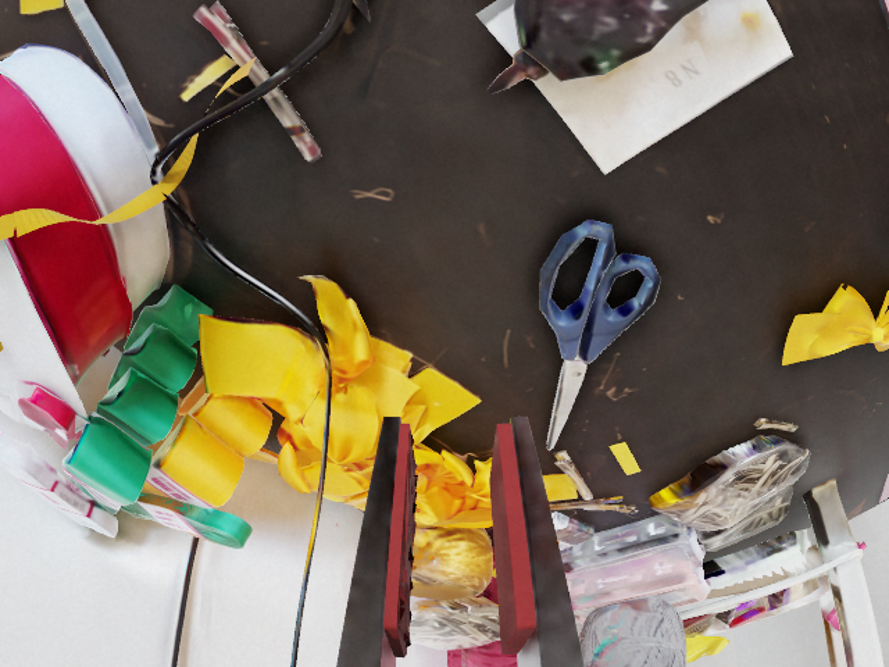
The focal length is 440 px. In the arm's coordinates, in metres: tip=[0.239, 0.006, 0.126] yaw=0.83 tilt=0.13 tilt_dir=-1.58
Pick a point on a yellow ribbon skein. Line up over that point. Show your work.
Yellow ribbon skein: at (197, 468)
Where the gripper would land: (476, 224)
Offset right in the image: about -0.121 m
Offset up in the image: about -0.084 m
Image right, in the arm's axes = (cos(yaw), sin(yaw)) = (cos(0.83), sin(0.83)) = (0.675, 0.738)
Image up, in the arm's axes = (-sin(yaw), cos(yaw)) = (-0.738, 0.675)
Move = offset right * image right + offset up * image up = -0.121 * (0.675, 0.738) + (-0.084) * (-0.738, 0.675) = (-0.020, -0.146) m
Target = tip + move = (0.239, 0.006) + (-0.020, -0.146) = (0.219, -0.140) m
Distance to move = sqrt((-0.020)^2 + (-0.146)^2) = 0.147 m
Lined up already (within 0.02 m)? 0.147 >= 0.02, so no
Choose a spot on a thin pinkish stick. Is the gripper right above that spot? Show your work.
Thin pinkish stick: at (225, 35)
Where the gripper would land: (476, 224)
Offset right in the image: about -0.092 m
Offset up in the image: about 0.084 m
Image right, in the arm's axes = (cos(yaw), sin(yaw)) = (cos(0.83), sin(0.83)) = (0.675, 0.738)
Image up, in the arm's axes = (-sin(yaw), cos(yaw)) = (-0.738, 0.675)
Move = offset right * image right + offset up * image up = -0.092 * (0.675, 0.738) + 0.084 * (-0.738, 0.675) = (-0.124, -0.011) m
Target = tip + move = (0.239, 0.006) + (-0.124, -0.011) = (0.115, -0.005) m
Distance to move = sqrt((-0.124)^2 + (-0.011)^2) = 0.124 m
Lined up (within 0.02 m)? 0.124 >= 0.02, so no
